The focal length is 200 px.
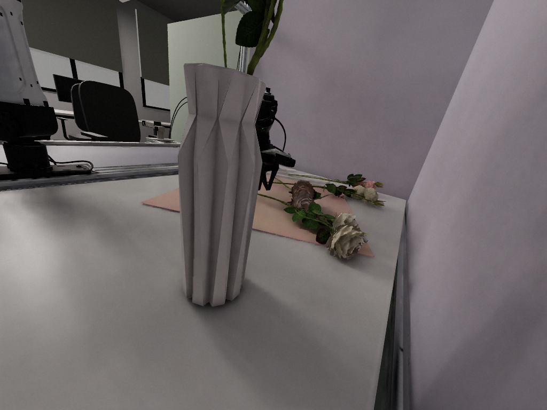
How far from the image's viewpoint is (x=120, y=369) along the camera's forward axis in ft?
0.535

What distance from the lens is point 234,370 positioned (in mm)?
175

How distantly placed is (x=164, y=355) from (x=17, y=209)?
1.383 ft

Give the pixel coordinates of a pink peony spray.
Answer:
[356,178]

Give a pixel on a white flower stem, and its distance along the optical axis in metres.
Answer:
(340, 244), 0.351 metres

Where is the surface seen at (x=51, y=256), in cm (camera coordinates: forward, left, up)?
(26.3, 30.0, -6.9)

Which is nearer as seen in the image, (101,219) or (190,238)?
(190,238)

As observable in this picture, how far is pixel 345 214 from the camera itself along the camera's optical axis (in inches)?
16.53

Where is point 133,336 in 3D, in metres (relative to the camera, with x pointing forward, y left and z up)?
(0.188, 0.135, -0.126)

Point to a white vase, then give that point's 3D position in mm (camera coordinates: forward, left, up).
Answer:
(209, 194), at (180, 59, 10)

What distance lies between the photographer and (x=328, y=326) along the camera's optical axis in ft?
0.752

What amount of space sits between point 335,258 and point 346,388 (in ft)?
0.676

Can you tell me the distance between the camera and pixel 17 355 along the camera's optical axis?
16.1 cm

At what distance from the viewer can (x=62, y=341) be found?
0.573 feet

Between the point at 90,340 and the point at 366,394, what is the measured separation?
25.4cm

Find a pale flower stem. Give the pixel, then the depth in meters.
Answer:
(302,198), 0.526 meters

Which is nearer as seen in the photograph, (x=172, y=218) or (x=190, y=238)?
(x=190, y=238)

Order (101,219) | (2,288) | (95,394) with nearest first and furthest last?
(95,394)
(2,288)
(101,219)

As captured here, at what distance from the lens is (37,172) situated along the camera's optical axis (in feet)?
1.488

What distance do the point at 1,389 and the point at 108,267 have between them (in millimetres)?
132

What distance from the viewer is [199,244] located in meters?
0.195
